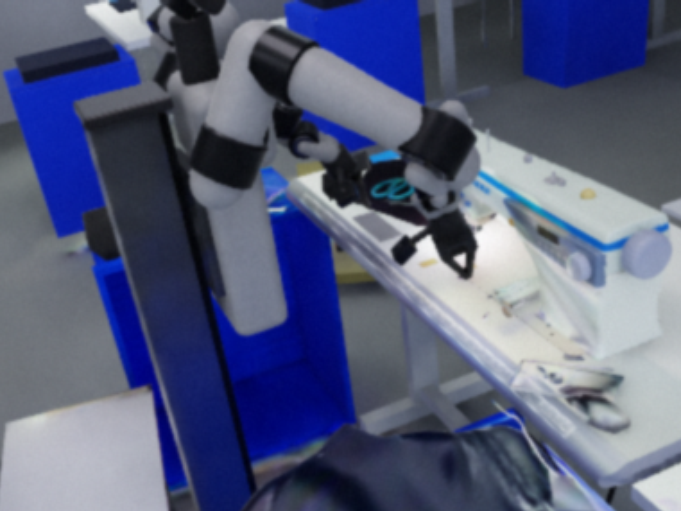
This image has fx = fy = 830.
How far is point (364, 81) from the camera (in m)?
1.02
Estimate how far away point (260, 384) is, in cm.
257.7
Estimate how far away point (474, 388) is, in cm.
240.2
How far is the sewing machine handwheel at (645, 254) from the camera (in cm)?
117.2
